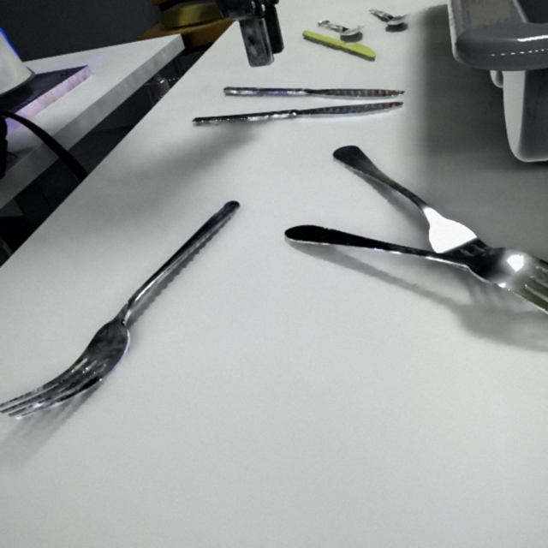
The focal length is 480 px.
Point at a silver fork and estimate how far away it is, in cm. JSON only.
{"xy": [113, 331], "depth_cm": 26.7}
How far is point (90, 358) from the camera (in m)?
0.262
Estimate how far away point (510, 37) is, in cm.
21.8
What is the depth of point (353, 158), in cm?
36.9
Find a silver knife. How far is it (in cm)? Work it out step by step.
Location: (270, 116)
Opposite edges: (191, 121), (399, 105)
Apparent size = √((399 - 191)² + (121 - 105)²) = 209 px
Actual size ≈ 21.0 cm
Distance from the camera = focal length × actual size / apparent size = 480 × 21.0 / 209 = 48.2 cm
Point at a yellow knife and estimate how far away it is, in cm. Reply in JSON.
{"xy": [368, 52], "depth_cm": 54.9}
